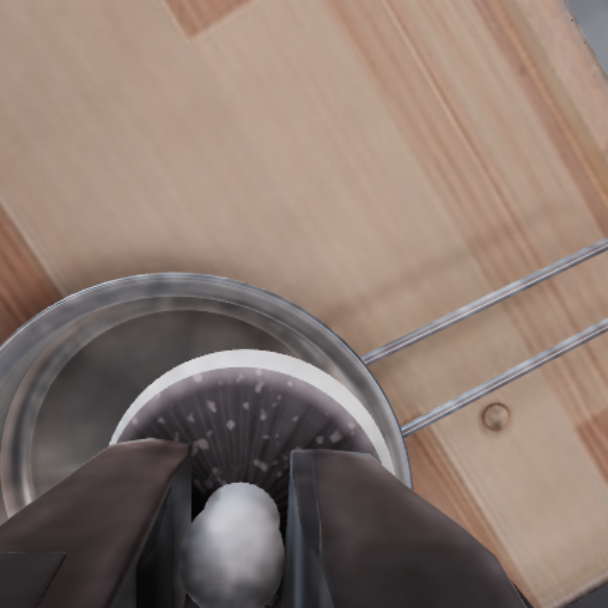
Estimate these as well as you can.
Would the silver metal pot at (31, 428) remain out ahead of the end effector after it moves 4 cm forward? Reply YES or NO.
YES.
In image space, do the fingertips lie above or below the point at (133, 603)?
Above.
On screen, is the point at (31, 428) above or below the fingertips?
Above.
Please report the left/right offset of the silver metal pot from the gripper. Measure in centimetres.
left: 5.1
